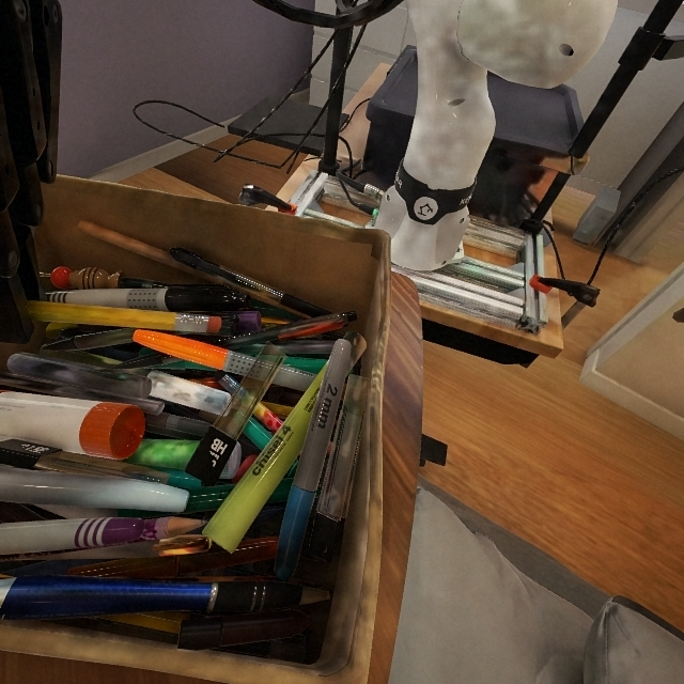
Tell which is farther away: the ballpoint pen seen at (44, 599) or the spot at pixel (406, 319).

spot at pixel (406, 319)

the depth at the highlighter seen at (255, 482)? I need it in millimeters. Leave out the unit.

172

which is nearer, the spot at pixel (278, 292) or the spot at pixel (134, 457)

spot at pixel (134, 457)

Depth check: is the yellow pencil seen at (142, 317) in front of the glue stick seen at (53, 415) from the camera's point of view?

yes

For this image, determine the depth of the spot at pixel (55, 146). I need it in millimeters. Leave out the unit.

134

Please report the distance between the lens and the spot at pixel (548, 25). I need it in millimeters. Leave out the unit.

341

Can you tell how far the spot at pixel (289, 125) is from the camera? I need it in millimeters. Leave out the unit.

965

